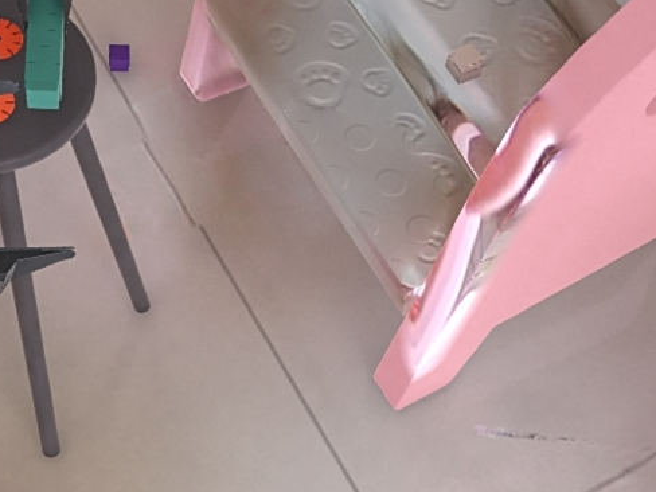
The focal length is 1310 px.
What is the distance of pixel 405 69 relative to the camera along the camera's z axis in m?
1.043

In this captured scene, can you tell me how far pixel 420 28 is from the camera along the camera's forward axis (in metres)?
1.051

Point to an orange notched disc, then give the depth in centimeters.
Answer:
(8, 32), 90.4 centimeters

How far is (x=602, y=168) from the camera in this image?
3.252 ft

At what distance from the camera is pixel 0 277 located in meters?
0.587

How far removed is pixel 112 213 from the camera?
3.572 feet

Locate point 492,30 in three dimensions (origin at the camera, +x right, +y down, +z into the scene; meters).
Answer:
(0.134, -0.176, 1.061)

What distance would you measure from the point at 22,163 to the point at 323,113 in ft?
1.254

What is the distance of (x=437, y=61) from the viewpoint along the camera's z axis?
103.6cm

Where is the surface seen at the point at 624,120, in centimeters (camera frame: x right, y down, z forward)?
(21.4, -9.1, 93.1)

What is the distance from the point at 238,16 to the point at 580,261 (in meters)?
0.389

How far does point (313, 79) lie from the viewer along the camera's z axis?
3.957 ft

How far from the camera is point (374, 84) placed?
121.1cm

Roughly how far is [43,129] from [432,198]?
1.304 ft
